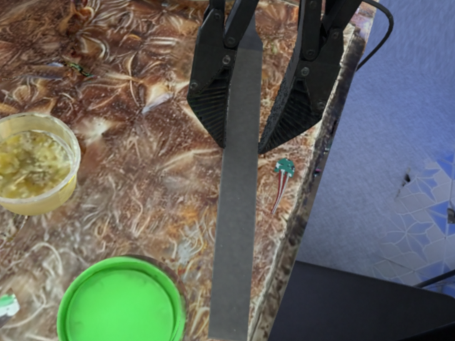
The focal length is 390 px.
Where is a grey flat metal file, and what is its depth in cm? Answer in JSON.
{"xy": [232, 219], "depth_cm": 25.6}
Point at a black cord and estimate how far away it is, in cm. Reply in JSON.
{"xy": [389, 30], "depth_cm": 46.6}
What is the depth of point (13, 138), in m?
0.284
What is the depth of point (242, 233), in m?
0.251
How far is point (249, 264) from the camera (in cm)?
24.1
